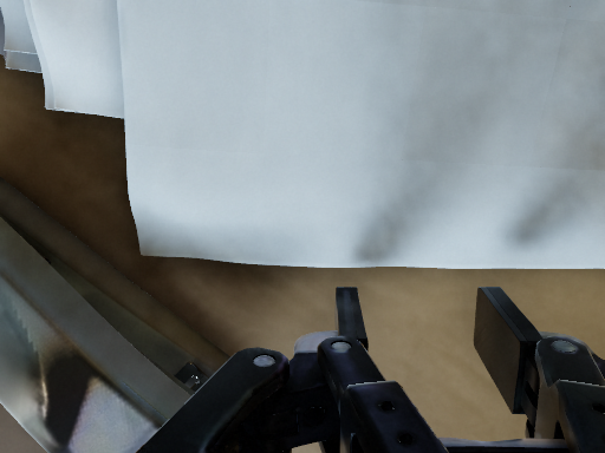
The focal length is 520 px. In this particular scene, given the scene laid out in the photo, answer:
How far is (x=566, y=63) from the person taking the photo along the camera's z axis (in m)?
0.144

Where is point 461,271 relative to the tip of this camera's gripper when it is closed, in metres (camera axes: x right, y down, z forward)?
(0.021, -0.012, 0.016)

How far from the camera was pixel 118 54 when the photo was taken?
5.73 inches

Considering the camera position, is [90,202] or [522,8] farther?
[90,202]

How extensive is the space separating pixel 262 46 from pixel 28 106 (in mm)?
88

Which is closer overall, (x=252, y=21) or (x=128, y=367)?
(x=252, y=21)

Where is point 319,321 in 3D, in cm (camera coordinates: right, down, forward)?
(0.6, 3.5, 19.2)

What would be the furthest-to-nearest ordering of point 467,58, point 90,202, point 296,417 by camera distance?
point 90,202, point 467,58, point 296,417

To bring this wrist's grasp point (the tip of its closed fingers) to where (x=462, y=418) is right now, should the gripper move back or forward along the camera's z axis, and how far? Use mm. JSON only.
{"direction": "forward", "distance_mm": 34}

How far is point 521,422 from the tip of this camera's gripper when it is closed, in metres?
0.078

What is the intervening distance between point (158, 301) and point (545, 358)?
0.427 feet

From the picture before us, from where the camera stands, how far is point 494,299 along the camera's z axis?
6.06 inches

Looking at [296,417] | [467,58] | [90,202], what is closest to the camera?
[296,417]

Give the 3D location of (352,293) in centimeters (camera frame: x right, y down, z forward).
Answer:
(1.6, 2.1, 16.2)

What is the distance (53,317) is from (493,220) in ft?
0.447

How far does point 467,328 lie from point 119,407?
0.403ft

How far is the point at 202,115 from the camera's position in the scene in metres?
0.141

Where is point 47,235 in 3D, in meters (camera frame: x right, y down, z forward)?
(-0.087, 0.003, 0.178)

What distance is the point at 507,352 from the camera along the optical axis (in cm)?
13.9

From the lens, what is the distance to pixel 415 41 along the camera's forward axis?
13.7 centimetres

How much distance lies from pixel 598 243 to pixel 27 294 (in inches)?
7.14

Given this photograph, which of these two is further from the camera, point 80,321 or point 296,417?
point 80,321

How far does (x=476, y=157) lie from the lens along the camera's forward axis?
0.502 feet

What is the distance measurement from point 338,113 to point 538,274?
99mm

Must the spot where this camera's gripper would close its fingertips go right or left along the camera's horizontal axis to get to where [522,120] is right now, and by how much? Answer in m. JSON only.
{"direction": "right", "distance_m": 0.027}

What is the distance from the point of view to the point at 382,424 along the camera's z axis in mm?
89

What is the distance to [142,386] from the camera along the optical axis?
0.155m
